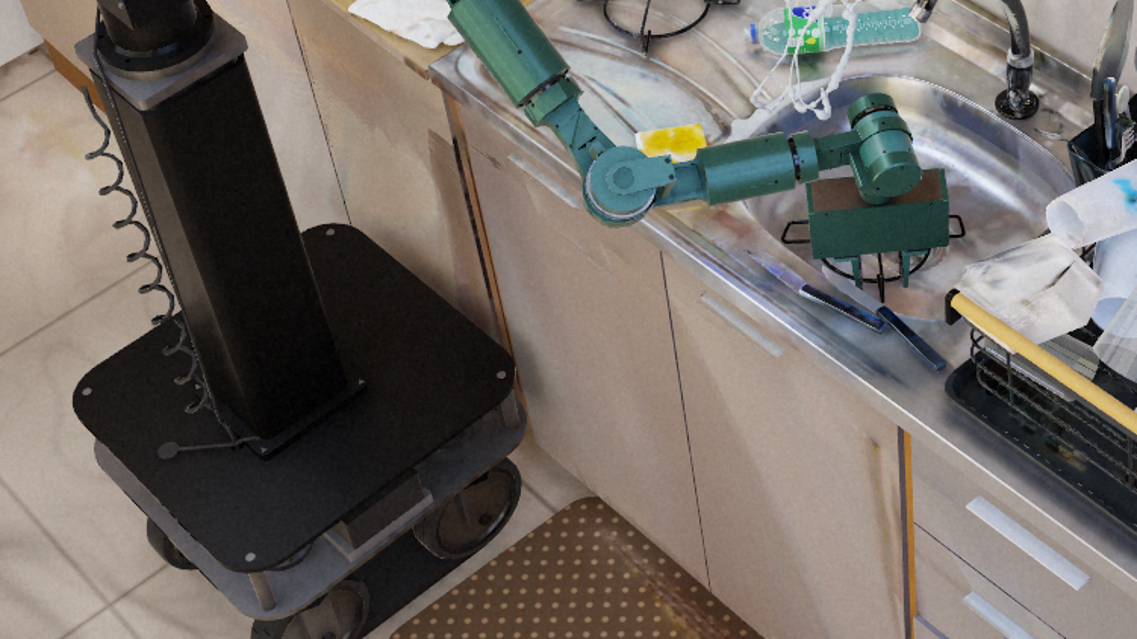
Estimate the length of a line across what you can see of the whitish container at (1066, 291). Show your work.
Physical size ≈ 12.0 cm
Edge pixels: (993, 254), (1089, 318)
Size in pixels = √((1089 - 993)² + (318 - 254)²) = 115 px
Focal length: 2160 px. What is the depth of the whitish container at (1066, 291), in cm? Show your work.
Distance = focal length × physical size / size in pixels = 2160 × 12.0 / 115 = 225.4 cm
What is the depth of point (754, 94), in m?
2.528
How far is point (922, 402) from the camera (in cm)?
224.7
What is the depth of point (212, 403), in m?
2.915
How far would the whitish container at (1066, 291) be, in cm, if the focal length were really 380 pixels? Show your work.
Distance = focal length × physical size / size in pixels = 380 × 12.0 / 115 = 39.7 cm
